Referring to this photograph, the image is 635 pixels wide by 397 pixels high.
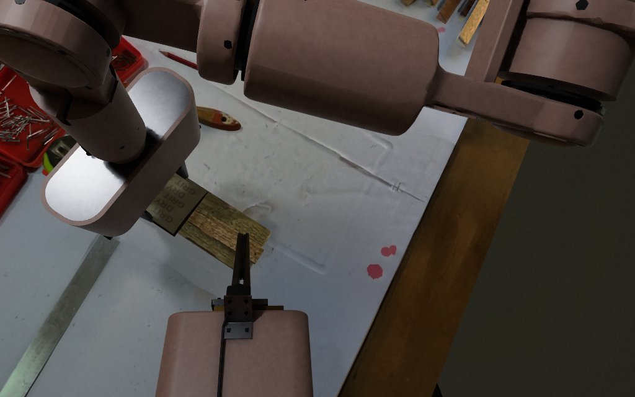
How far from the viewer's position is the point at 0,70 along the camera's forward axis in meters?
0.579

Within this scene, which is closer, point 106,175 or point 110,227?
point 106,175

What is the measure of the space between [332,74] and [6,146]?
558mm

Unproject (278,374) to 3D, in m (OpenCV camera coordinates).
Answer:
(-0.038, 0.170, 0.405)

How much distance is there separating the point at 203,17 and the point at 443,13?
2.036 ft

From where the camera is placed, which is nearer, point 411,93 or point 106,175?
point 411,93

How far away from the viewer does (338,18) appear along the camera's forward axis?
0.681 feet

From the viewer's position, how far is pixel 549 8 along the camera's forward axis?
22.1cm

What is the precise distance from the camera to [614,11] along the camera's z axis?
0.209 metres

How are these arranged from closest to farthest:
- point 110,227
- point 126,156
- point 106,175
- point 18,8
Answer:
point 18,8
point 126,156
point 106,175
point 110,227

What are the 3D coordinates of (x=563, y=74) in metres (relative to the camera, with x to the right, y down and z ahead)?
(0.131, -0.066, 0.223)

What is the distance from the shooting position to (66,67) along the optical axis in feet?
0.660

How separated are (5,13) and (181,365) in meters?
0.324

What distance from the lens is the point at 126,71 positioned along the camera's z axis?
1.979ft

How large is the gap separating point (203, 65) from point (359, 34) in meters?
0.081

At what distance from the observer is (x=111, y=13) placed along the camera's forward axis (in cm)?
20.8

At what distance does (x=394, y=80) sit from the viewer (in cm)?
21.4
